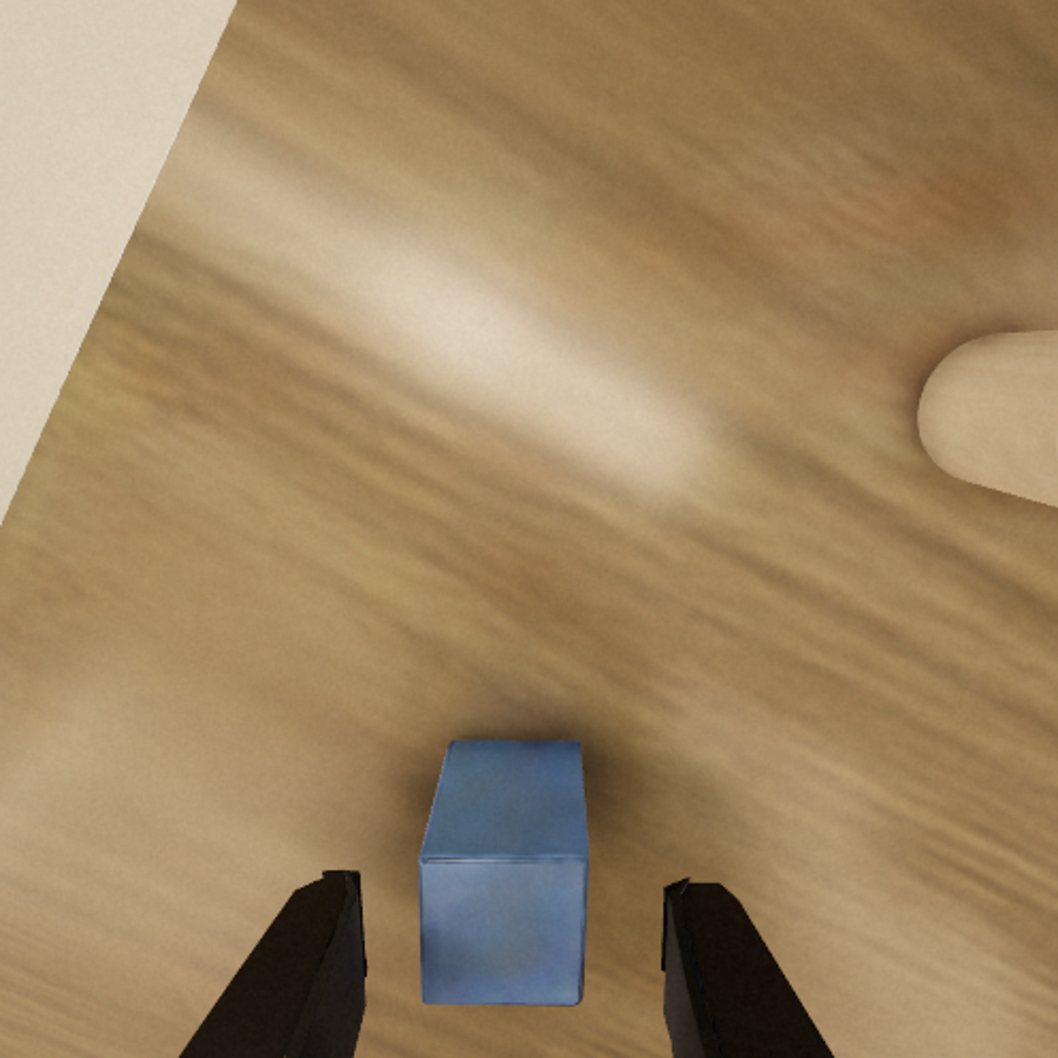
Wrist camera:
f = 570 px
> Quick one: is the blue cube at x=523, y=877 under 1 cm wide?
No
